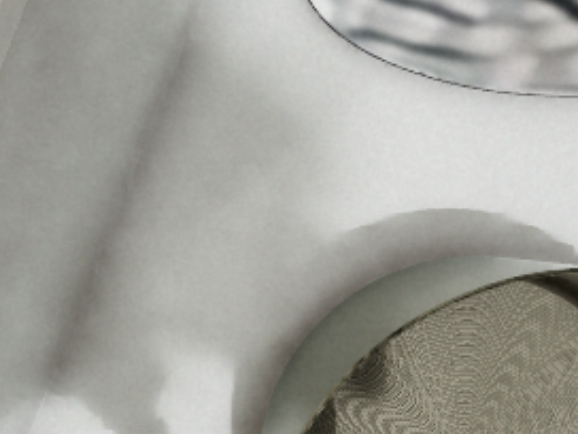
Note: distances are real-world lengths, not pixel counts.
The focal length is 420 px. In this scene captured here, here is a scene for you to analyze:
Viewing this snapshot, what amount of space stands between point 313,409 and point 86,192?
68mm

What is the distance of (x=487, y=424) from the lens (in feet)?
0.387

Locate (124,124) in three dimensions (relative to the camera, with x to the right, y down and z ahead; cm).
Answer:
(-4.0, -2.1, 9.9)

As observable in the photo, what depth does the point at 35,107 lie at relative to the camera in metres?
0.070

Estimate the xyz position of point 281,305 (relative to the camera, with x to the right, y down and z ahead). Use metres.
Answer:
(-0.004, 0.025, 0.115)

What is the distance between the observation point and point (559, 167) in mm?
122

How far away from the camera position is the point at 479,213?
12.0cm

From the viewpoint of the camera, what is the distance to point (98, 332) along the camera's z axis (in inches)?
4.32

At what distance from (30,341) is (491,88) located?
0.132 metres

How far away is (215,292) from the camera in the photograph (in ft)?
0.371

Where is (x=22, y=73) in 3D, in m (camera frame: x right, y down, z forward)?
(-0.043, -0.022, 0.065)

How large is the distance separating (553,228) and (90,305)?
0.420 ft

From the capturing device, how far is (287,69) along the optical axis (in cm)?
11.6

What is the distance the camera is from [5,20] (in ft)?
0.196

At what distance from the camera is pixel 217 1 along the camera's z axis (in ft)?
0.377
